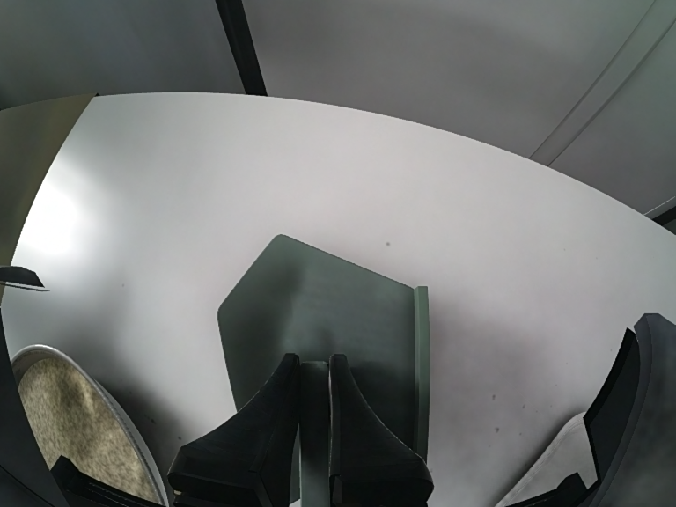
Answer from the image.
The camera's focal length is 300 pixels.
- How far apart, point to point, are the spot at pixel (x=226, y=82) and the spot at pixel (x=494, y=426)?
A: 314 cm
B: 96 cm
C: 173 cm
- B
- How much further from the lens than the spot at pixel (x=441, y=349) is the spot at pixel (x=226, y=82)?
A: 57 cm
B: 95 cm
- A
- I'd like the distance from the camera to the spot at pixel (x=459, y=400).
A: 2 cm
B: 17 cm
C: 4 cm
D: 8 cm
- B
